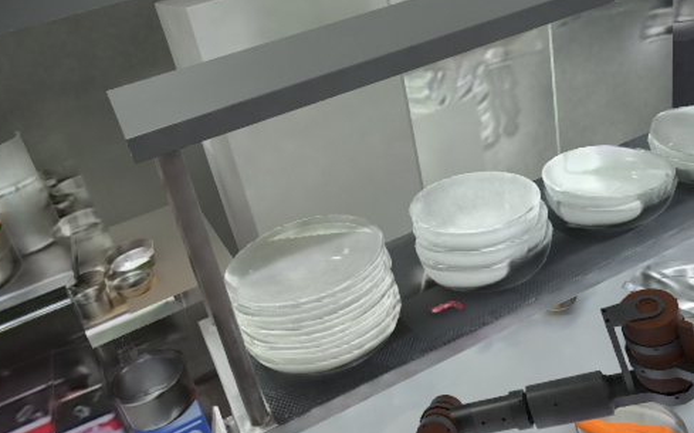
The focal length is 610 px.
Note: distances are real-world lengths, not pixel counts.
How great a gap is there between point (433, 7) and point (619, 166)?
46.8cm

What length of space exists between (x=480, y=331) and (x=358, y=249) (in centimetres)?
20.6

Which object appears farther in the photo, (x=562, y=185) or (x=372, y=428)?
(x=372, y=428)

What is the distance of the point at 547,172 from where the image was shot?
42.19 inches

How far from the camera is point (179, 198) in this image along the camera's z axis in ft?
2.086

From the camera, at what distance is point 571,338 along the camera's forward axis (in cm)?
150.2

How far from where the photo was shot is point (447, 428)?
0.830 meters

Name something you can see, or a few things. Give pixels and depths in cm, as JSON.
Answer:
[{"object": "large white bowl", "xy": [356, 253], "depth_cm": 88.5}, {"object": "wide white bowl", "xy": [615, 169], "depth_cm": 108.9}, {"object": "deep white bowl", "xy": [493, 205], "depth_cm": 101.1}]

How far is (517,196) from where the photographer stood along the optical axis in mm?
981

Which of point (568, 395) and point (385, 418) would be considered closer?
point (568, 395)

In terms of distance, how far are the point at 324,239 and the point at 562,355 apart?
818 millimetres

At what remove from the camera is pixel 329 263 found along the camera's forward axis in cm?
89.6

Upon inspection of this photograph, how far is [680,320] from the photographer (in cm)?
69.8

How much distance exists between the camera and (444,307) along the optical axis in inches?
35.25

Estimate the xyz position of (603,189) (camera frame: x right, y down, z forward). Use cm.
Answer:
(44.1, -4.6, 105.9)

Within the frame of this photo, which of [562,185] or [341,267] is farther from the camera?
[562,185]

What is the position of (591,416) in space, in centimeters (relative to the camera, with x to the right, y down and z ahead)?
(31.4, 25.7, 79.4)

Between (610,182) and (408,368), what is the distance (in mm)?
523
